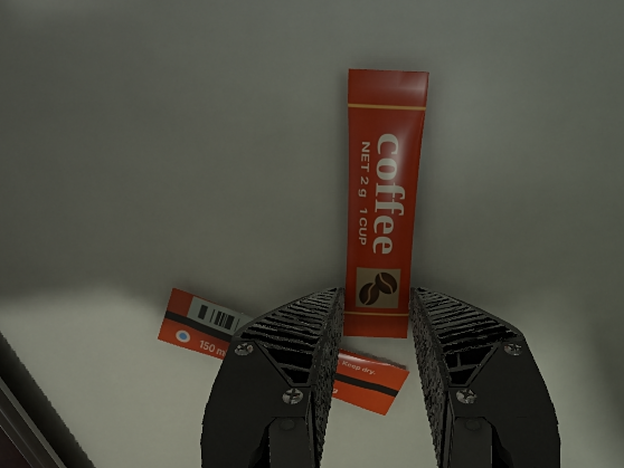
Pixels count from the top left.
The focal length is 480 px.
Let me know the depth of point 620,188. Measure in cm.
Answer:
The depth is 15.6 centimeters.
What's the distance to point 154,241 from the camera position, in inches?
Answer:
7.3 inches, roughly.
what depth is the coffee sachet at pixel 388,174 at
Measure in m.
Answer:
0.159 meters, roughly.
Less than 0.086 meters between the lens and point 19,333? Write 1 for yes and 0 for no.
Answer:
0
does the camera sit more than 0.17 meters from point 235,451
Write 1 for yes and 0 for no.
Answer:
0
